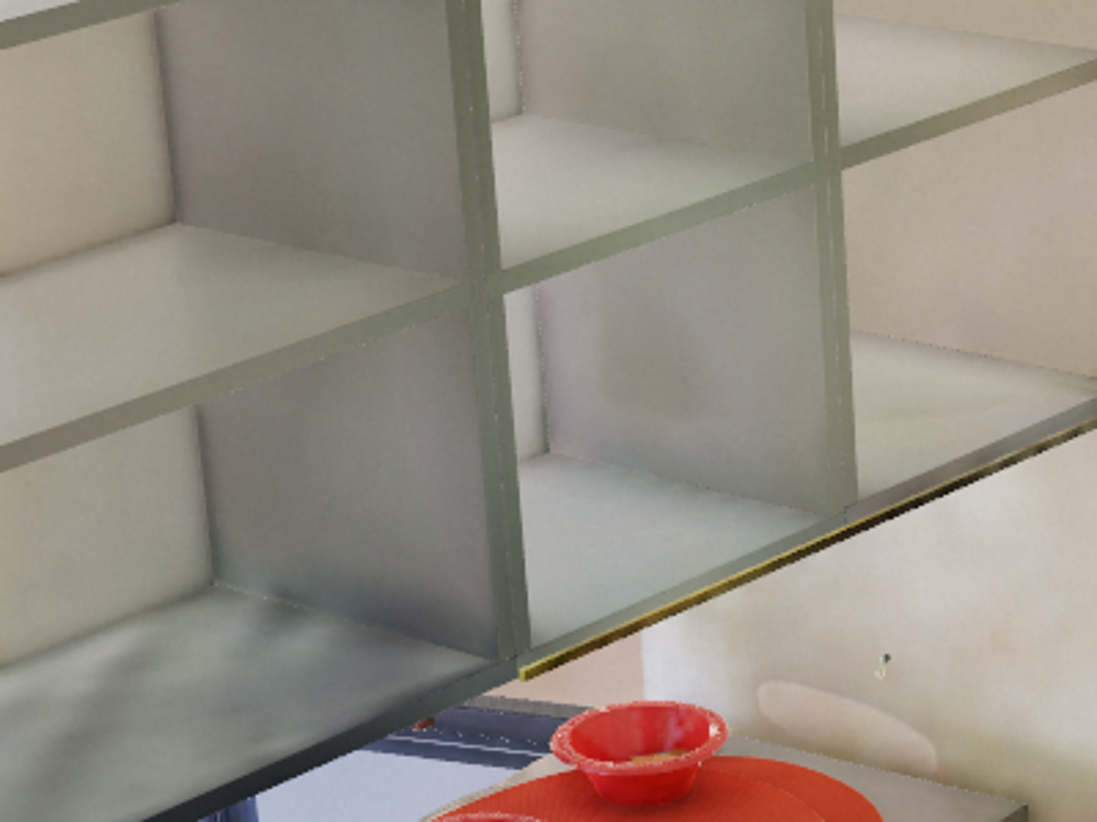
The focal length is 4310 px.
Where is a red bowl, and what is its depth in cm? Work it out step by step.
Location: (608, 740)
Edges: (553, 753), (714, 753)
Size in the image = 714 - 553 = 161 px
Real size ≈ 13.6 cm
Depth = focal length · real size / size in the image = 4310 · 13.6 / 161 = 364.1 cm
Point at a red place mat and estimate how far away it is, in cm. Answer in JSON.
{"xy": [842, 820], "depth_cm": 356.8}
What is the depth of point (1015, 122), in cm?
341.9
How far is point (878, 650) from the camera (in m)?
3.708
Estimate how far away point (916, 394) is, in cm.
342.7
